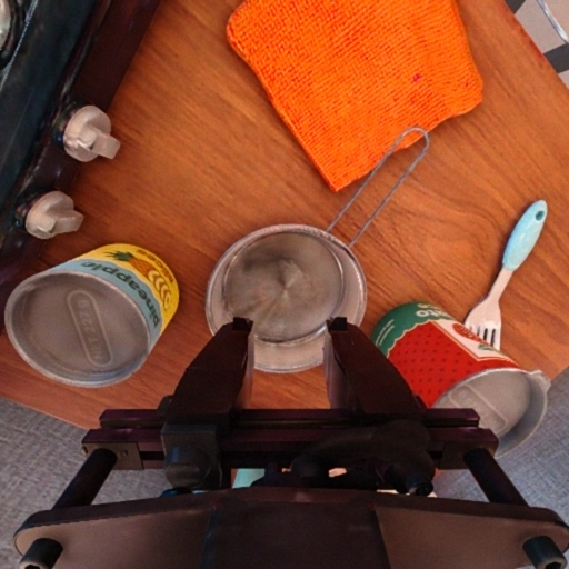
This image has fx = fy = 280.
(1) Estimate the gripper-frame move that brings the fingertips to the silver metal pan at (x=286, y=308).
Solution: 0.1cm left; 2.5cm down; 8.6cm forward
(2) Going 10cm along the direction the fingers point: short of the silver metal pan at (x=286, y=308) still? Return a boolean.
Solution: False
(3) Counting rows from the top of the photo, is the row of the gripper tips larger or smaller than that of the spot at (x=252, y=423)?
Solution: Smaller
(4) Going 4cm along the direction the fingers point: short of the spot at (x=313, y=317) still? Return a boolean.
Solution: True
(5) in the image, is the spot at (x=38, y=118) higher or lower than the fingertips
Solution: Higher
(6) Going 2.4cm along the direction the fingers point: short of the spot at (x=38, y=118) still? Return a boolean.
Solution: True
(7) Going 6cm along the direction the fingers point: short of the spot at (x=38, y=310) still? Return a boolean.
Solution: False
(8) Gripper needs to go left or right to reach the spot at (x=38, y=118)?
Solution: left
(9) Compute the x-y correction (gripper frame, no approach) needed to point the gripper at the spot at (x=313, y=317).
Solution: 2.0cm right; 3.2cm down
